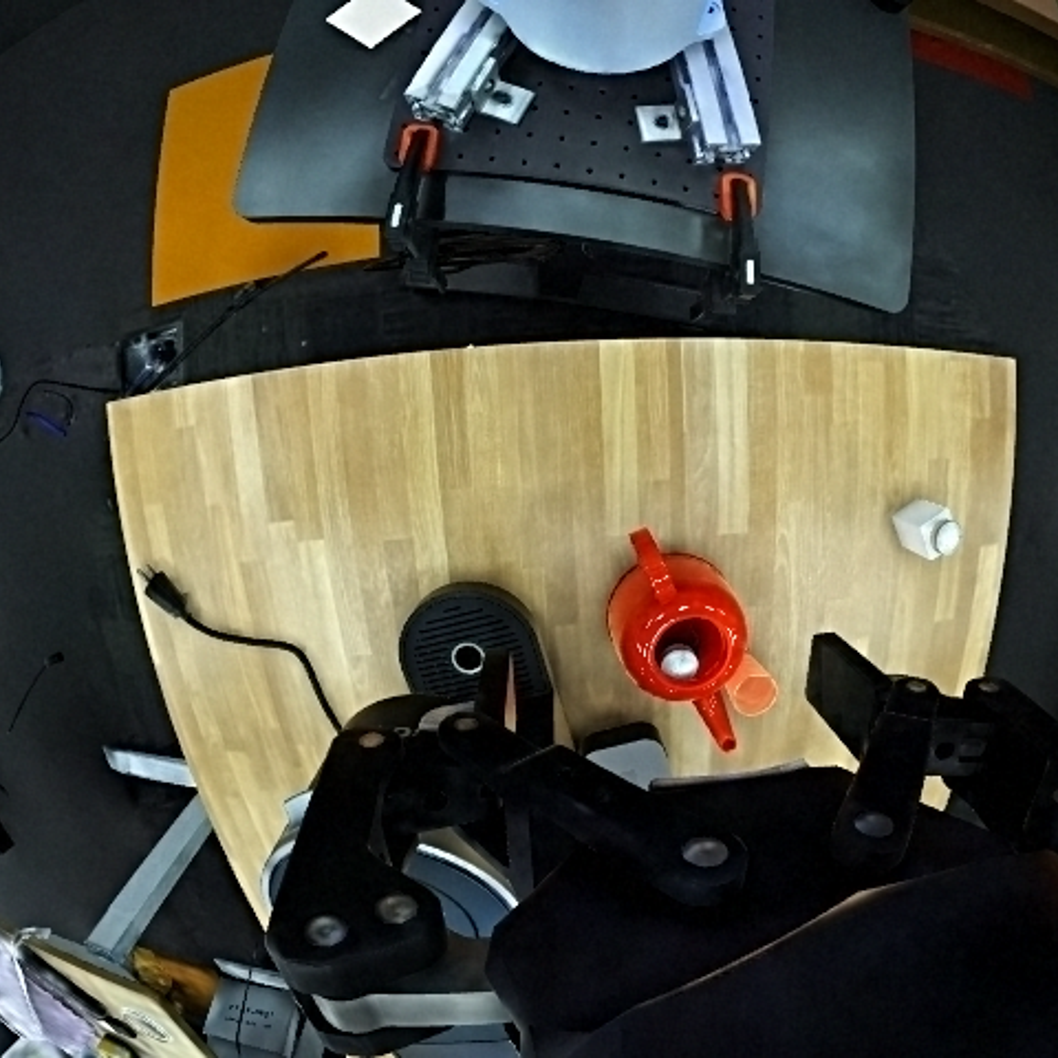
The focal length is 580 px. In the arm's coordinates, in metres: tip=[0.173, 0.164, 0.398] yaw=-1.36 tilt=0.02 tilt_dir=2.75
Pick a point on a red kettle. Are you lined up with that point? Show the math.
Red kettle: at (640, 602)
Spot straight below the gripper: (591, 492)
Error right in the picture ≈ 0.031 m
Error up in the picture ≈ -0.071 m
Picture right, in the arm's axes = (cos(yaw), sin(yaw)) = (cos(-1.36), sin(-1.36)) = (0.209, -0.978)
Picture up, in the arm's axes = (-sin(yaw), cos(yaw)) = (0.978, 0.209)
Move = error right * picture right + error up * picture up = 0.031 * (0.209, -0.978) + (-0.071) * (0.978, 0.209) = (-0.063, -0.045) m
Goal = tip + move = (0.173, 0.164) + (-0.063, -0.045) = (0.110, 0.119) m
Distance to move = sqrt((-0.063)^2 + (-0.045)^2) = 0.077 m
Lined up (within 0.02 m)? 0.077 >= 0.02, so no
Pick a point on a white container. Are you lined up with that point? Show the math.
White container: at (924, 532)
Spot straight below the gripper: (591, 492)
Error right in the picture ≈ 0.283 m
Error up in the picture ≈ -0.029 m
Picture right, in the arm's axes = (cos(yaw), sin(yaw)) = (cos(-1.36), sin(-1.36)) = (0.209, -0.978)
Picture up, in the arm's axes = (-sin(yaw), cos(yaw)) = (0.978, 0.209)
Move = error right * picture right + error up * picture up = 0.283 * (0.209, -0.978) + (-0.029) * (0.978, 0.209) = (0.031, -0.283) m
Goal = tip + move = (0.173, 0.164) + (0.031, -0.283) = (0.204, -0.119) m
Distance to move = sqrt(0.031^2 + (-0.283)^2) = 0.285 m
Lined up (within 0.02 m)? 0.285 >= 0.02, so no
